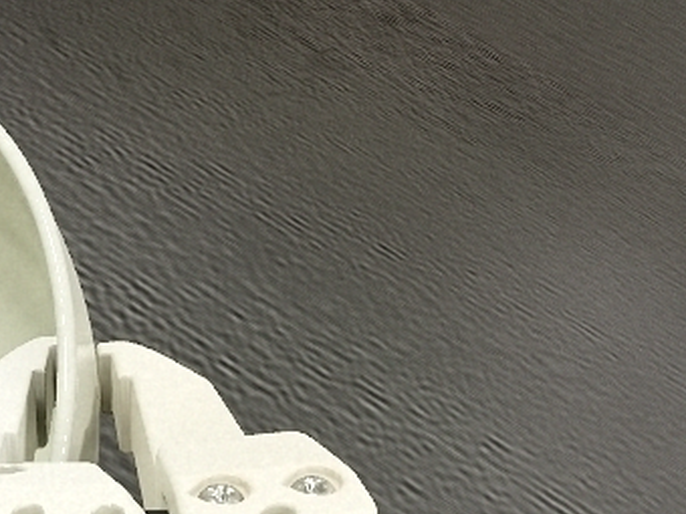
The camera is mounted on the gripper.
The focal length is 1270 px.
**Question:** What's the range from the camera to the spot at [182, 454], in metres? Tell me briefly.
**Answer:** 0.144 m or so.

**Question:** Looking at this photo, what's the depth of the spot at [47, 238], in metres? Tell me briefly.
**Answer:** I'd estimate 0.186 m.

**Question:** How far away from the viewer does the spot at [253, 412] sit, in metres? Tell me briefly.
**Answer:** Somewhere near 0.340 m.

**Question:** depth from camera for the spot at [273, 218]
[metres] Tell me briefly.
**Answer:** Its depth is about 0.389 m.

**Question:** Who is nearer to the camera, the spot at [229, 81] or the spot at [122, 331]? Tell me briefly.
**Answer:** The spot at [122, 331] is closest.

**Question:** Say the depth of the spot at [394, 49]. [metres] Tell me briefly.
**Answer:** Looks like 0.470 m.

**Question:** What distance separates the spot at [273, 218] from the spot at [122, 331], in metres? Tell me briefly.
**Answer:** 0.070 m

